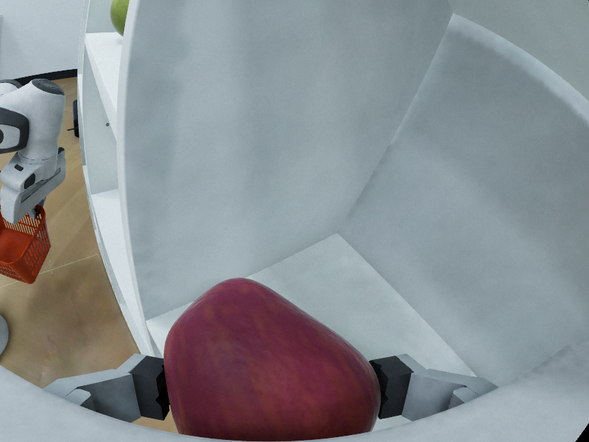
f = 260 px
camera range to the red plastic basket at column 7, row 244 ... 350 millimetres
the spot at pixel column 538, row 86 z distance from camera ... 115 millimetres
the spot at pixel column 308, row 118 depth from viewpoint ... 110 millimetres
